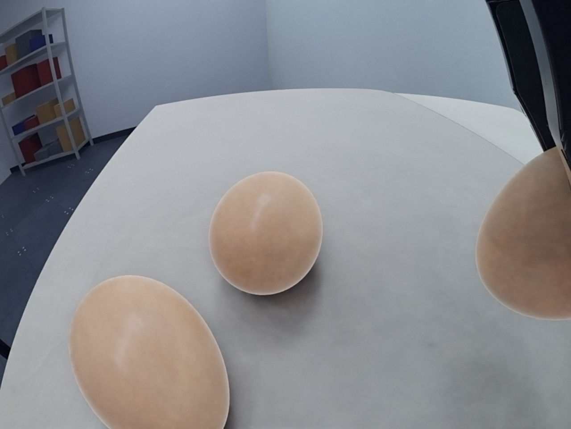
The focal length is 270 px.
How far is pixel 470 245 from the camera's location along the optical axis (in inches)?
4.37

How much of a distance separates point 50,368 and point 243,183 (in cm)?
10.6

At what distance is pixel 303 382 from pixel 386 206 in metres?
0.100

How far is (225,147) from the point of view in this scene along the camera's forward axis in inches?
8.14

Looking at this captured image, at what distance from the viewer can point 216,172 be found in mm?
174

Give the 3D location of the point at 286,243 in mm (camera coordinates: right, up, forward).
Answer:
(0, -8, 75)

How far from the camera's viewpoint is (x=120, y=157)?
21.0 centimetres

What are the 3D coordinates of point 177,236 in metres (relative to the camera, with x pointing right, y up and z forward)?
(-0.053, -0.011, 0.124)

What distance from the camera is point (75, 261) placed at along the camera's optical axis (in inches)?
4.30

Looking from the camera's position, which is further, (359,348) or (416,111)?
(416,111)

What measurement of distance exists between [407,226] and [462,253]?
31 millimetres

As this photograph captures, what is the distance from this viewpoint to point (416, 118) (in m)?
0.270

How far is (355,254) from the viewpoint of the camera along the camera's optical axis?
0.112 metres

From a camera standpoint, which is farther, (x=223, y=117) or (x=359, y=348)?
(x=223, y=117)

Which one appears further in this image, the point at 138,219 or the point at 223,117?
the point at 223,117

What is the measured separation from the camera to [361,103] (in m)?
0.311

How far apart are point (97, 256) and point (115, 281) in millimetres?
80
